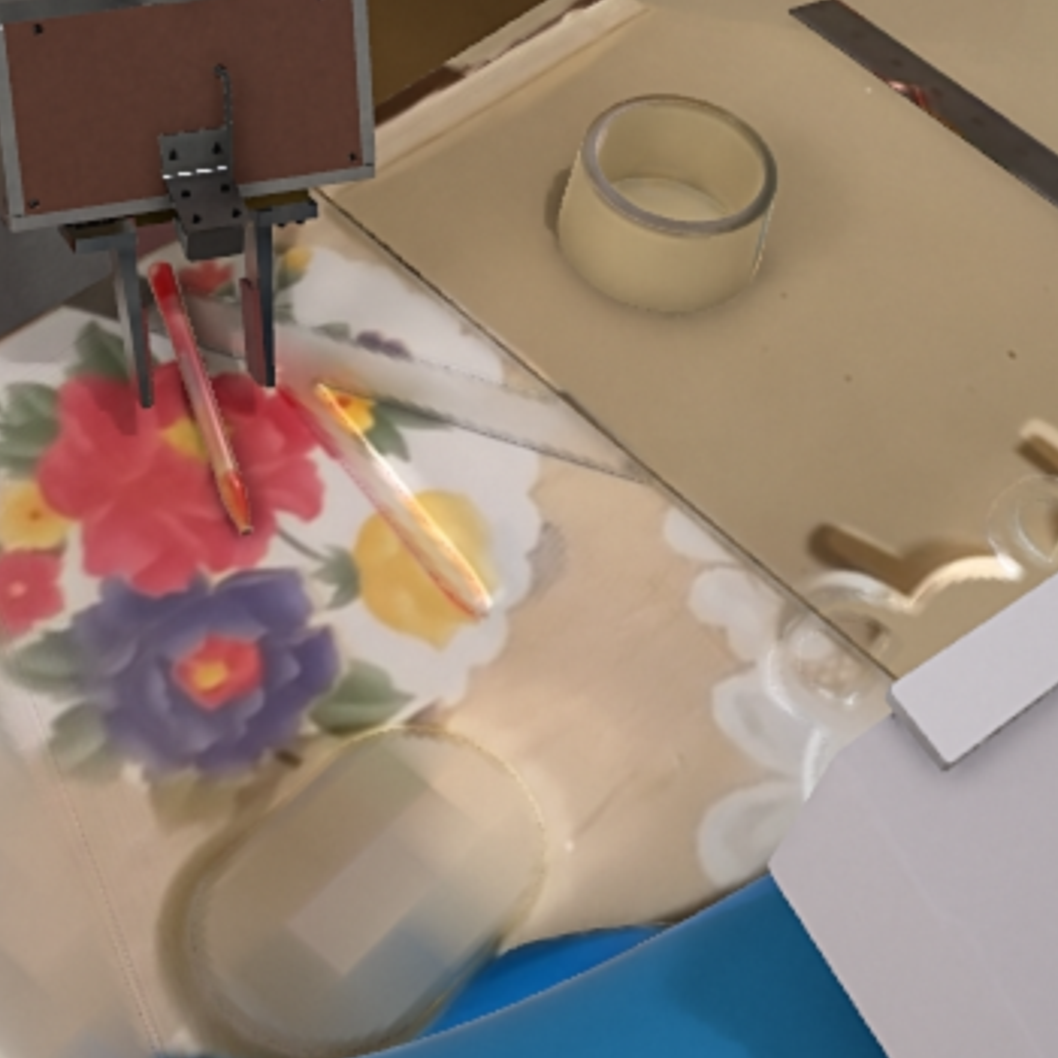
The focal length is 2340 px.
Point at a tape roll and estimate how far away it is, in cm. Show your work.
Pixel: (699, 231)
Edge pixels: (642, 308), (694, 97)
Size in the image = √((694 − 642)² + (308 − 97)²) = 217 px
Physical size ≈ 10.3 cm
Depth = focal length × physical size / size in the image = 2340 × 10.3 / 217 = 111.1 cm
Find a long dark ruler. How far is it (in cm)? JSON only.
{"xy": [1032, 164], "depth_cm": 113.9}
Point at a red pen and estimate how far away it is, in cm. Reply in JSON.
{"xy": [170, 303], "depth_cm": 102.7}
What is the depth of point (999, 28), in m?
1.208
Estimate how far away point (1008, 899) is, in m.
0.610
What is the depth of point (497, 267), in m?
1.068
